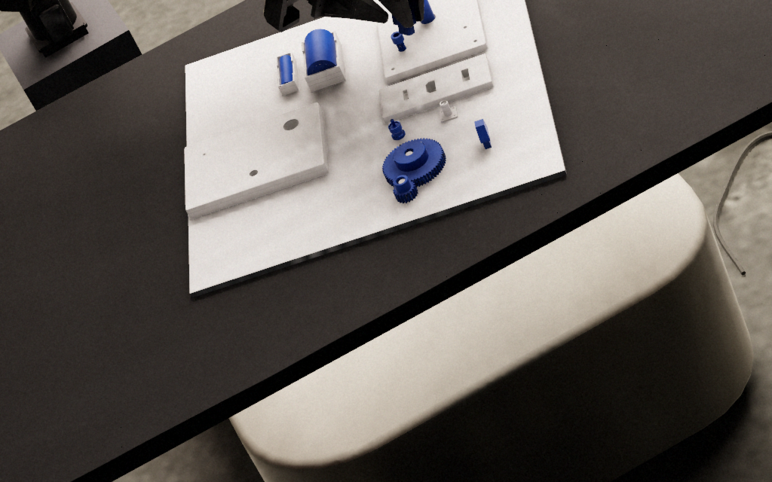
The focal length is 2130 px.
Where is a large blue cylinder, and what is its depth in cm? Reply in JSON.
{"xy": [317, 49], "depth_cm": 224.0}
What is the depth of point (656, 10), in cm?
215.4
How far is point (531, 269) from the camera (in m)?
2.637
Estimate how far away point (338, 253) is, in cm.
205.0
